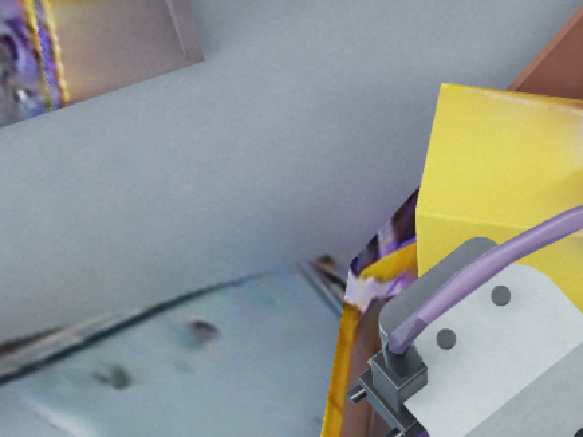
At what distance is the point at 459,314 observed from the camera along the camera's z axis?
1.025 metres

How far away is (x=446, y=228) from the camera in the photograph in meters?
1.133

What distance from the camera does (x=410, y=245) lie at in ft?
4.203

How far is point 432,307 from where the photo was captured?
3.216 ft

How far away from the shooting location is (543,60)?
129.5 centimetres

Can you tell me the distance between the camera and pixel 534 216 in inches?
44.27

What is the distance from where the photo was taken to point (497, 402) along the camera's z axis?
3.327 ft

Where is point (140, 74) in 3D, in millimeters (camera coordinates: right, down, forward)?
(-57, -54, 1383)

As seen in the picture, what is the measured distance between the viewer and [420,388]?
101.5 centimetres

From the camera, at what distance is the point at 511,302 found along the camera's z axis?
102.5 centimetres
